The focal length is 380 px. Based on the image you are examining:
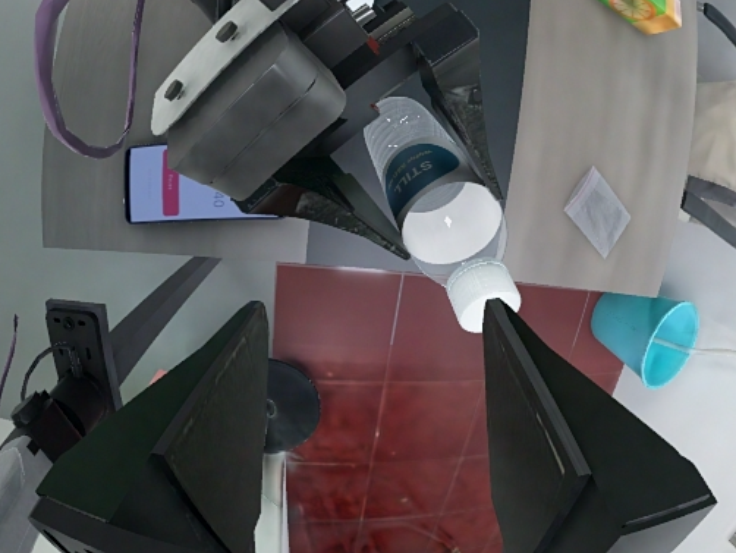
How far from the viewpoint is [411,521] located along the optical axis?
1559 mm

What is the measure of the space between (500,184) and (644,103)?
25.8cm

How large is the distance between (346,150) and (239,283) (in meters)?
0.881

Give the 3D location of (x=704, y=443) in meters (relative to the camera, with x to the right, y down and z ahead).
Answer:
(1.321, 0.654, 0.965)

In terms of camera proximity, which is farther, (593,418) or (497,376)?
(497,376)

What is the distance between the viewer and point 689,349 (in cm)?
104.2

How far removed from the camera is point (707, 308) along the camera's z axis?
1.071 m

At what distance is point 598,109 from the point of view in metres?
0.362

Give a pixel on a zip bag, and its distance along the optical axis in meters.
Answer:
[604,204], 0.388 meters

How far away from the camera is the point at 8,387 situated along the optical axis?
3.480 ft

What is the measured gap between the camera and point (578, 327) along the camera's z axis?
1.384 meters

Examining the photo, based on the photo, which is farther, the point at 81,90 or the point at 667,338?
the point at 667,338

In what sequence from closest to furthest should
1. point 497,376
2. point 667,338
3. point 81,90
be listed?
point 497,376 → point 81,90 → point 667,338

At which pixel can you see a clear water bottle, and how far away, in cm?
(453,210), 18.3 cm

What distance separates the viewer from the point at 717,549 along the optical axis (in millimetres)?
719

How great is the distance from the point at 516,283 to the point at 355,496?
3.646 feet

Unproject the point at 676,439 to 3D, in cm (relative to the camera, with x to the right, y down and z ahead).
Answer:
(129.2, 68.0, 111.1)

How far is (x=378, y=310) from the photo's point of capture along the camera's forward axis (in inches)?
48.05

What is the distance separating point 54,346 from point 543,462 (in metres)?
0.413
